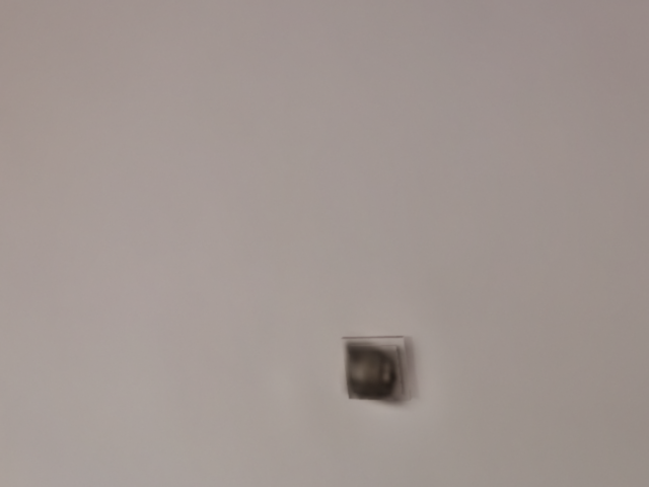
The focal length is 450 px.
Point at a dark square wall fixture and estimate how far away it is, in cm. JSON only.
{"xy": [385, 377], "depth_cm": 60.1}
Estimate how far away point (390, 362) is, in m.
0.597
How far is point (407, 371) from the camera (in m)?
0.596
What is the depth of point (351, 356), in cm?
61.5
